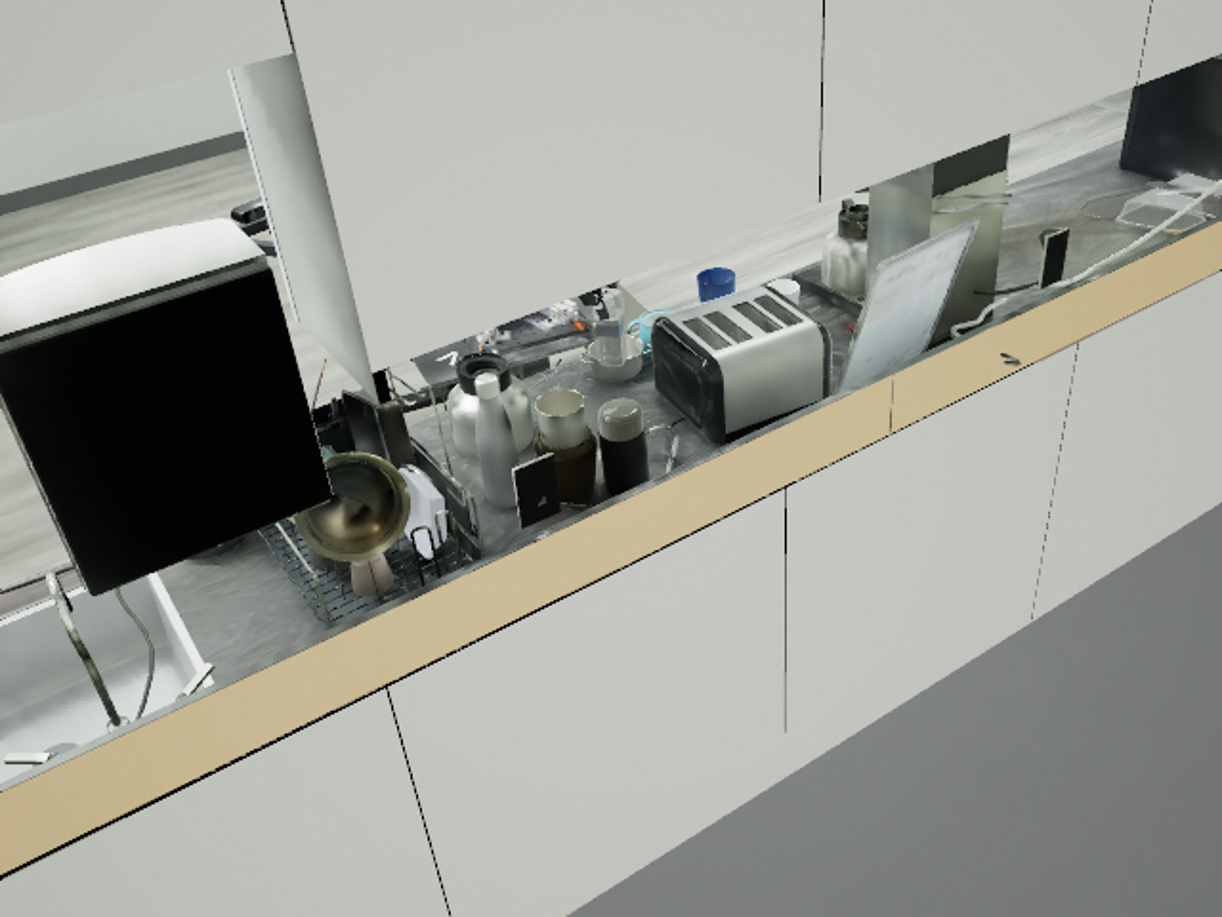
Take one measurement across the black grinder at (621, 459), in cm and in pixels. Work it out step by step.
Real span ≈ 8.5 cm
Opposite edges: (601, 462), (648, 457)
Span in the image = √((648 − 601)² + (462 − 457)²) = 47 px
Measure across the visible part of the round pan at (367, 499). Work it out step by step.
Real span ≈ 18.1 cm
Opposite edges: (330, 559), (383, 459)
Span in the image = √((383 − 330)² + (559 − 459)²) = 113 px
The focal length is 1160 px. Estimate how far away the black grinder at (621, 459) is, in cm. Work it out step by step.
Depth = focal length × real span / span in the image = 1160 × 8.5 / 47 = 209.8 cm
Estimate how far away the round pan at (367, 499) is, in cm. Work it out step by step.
Depth = focal length × real span / span in the image = 1160 × 18.1 / 113 = 185.8 cm
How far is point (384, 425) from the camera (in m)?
1.98
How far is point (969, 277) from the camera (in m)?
2.44
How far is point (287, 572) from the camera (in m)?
1.97
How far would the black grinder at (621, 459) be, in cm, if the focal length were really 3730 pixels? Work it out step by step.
Depth = focal length × real span / span in the image = 3730 × 8.5 / 47 = 674.6 cm
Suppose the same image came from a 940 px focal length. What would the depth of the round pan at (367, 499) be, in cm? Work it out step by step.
Depth = focal length × real span / span in the image = 940 × 18.1 / 113 = 150.6 cm
